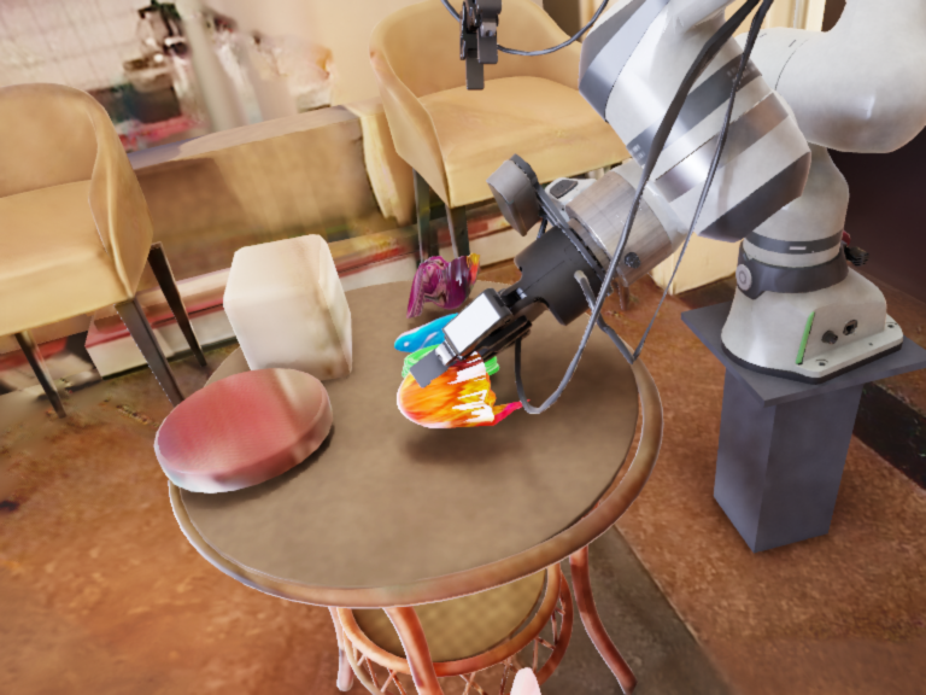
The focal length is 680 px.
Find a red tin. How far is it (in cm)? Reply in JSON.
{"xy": [283, 425], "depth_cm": 60.8}
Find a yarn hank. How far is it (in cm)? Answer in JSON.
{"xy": [467, 387], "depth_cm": 56.8}
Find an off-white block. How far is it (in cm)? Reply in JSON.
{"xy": [273, 323], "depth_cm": 67.3}
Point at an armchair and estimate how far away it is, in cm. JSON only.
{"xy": [99, 238], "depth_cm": 123.8}
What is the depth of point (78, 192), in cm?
147.1
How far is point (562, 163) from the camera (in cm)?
143.0
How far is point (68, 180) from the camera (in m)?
1.558
